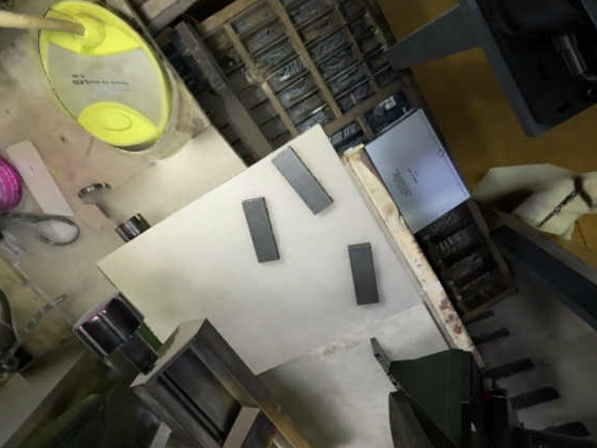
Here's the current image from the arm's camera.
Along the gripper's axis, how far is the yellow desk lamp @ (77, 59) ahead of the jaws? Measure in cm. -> 25.5 centimeters.
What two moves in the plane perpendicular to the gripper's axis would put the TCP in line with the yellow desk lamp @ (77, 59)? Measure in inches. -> 9.7 inches left, 9.6 inches up.
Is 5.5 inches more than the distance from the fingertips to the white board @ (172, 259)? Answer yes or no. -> No.
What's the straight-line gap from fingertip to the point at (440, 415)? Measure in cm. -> 21.8 centimeters.
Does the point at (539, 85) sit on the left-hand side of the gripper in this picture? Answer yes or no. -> No.
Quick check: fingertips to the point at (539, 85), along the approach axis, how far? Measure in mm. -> 133 millimeters.
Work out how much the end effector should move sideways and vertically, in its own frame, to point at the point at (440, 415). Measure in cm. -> 12.9 centimeters right, 9.4 centimeters down.
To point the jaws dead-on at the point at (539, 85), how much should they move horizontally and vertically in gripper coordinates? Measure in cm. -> 20.7 centimeters right, 16.3 centimeters up.
